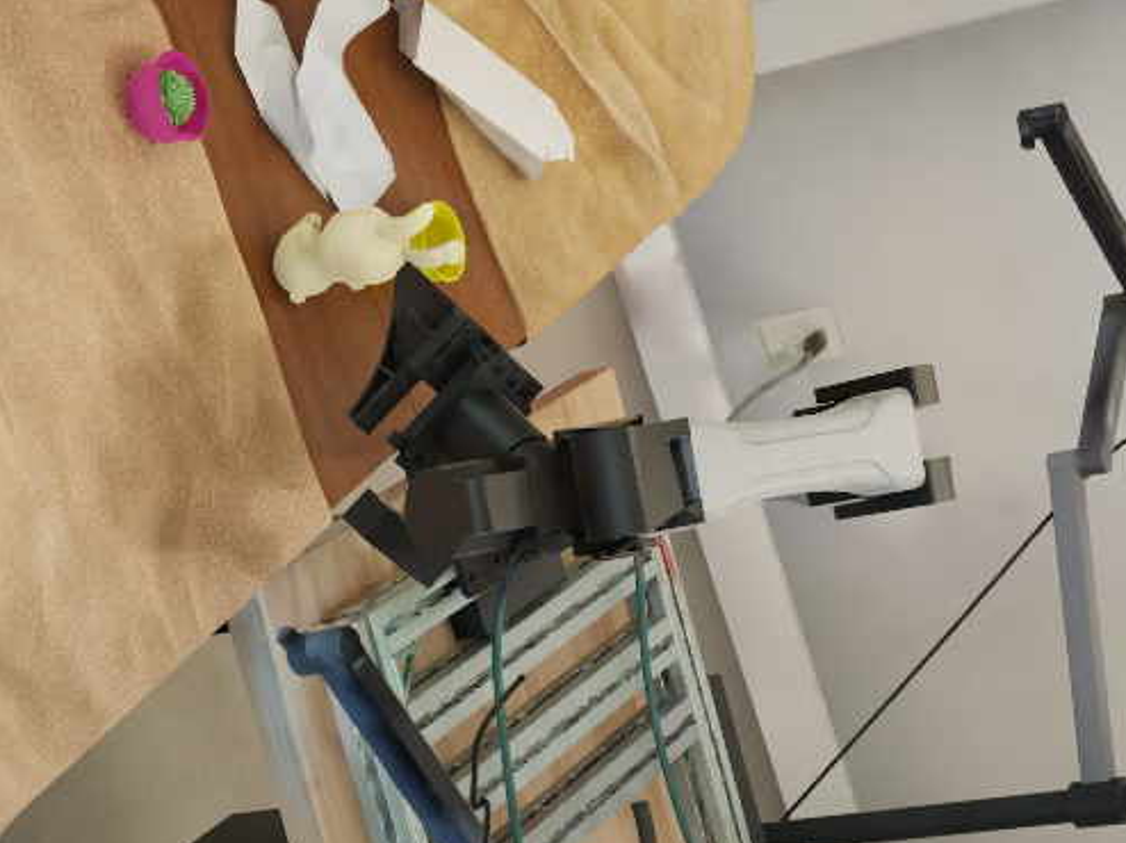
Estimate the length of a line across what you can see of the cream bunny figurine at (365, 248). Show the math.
True size ≈ 5.4 cm
Opposite edges: (357, 207), (373, 284)
Size in pixels = √((373 − 357)² + (284 − 207)²) = 79 px
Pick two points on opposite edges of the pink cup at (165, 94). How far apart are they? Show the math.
True size ≈ 5.8 cm
Opposite edges: (162, 52), (170, 143)
Size in pixels = √((170 − 162)² + (143 − 52)²) = 91 px
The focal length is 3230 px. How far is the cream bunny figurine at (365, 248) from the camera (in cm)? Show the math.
Depth = focal length × true size / size in pixels = 3230 × 5.4 / 79 = 220.8 cm
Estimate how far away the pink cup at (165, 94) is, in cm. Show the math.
Depth = focal length × true size / size in pixels = 3230 × 5.8 / 91 = 205.9 cm
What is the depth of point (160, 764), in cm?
325.7
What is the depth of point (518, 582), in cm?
245.9
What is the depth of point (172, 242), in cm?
210.3
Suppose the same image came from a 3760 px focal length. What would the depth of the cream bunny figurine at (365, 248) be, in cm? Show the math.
Depth = focal length × true size / size in pixels = 3760 × 5.4 / 79 = 257.0 cm
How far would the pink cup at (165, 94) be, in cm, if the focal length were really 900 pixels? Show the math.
Depth = focal length × true size / size in pixels = 900 × 5.8 / 91 = 57.4 cm
